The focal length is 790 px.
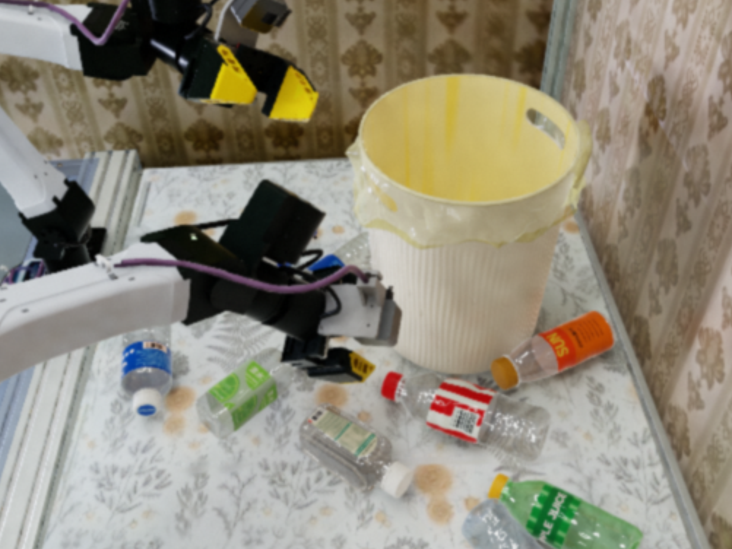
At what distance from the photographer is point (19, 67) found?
1288mm

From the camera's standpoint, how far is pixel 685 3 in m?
0.854

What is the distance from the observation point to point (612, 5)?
107.7 cm

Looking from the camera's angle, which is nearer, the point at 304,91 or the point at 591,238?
the point at 304,91

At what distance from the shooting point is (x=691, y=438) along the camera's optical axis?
0.903 m

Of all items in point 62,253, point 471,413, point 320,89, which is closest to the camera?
point 471,413

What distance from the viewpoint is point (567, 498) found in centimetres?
83.3

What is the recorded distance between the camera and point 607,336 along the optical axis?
3.317 feet

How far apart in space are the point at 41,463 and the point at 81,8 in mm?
538

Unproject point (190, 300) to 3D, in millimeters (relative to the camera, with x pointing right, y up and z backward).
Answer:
(-147, -21, -663)

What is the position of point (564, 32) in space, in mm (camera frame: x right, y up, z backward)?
(320, 389, -1274)

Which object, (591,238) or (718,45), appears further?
(591,238)

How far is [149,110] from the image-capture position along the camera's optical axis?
1358mm

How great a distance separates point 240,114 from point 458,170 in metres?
0.472

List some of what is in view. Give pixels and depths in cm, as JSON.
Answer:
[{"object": "clear rectangular bottle", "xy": [349, 440], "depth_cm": 89.3}, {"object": "cream bin", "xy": [460, 286], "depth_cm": 90.2}, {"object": "plastic bottle", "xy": [482, 427], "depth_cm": 91.7}]

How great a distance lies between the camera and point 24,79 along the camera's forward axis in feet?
4.276

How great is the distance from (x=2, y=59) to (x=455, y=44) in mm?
734

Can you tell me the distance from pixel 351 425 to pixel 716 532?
41.2cm
